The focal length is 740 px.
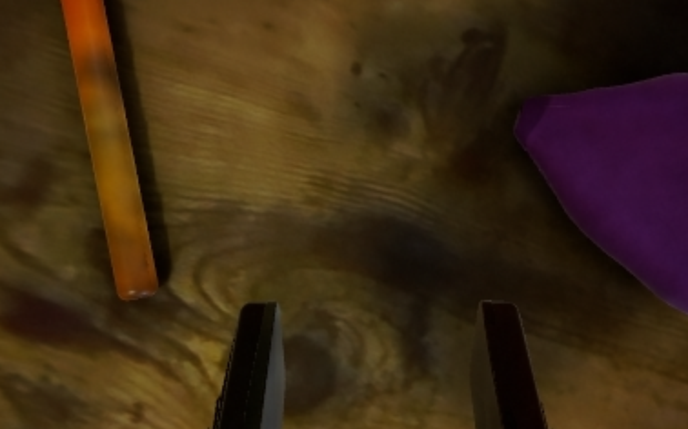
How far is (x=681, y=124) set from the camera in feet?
0.695

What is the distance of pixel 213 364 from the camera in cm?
23.3

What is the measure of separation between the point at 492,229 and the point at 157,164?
0.110 meters

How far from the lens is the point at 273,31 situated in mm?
239

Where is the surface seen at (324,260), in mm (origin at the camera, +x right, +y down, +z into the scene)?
(-6, 15, 238)

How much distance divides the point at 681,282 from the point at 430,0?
0.119 meters

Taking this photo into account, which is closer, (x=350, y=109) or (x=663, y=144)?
(x=663, y=144)

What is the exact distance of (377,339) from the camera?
0.238 meters

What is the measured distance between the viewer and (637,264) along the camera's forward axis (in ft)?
0.731

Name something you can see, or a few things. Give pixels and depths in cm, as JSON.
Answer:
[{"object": "red-orange marker", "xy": [106, 124], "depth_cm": 22.1}]

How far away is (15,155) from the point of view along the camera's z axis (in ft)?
0.756

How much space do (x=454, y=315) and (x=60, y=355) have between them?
4.83 inches

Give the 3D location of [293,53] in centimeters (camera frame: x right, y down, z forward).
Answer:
(-1.6, -5.2, 24.0)

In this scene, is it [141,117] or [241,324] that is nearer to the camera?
[241,324]

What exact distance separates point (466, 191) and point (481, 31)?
2.13 inches

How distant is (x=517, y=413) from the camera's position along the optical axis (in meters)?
0.107

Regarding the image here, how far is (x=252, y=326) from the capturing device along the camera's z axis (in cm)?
12.2
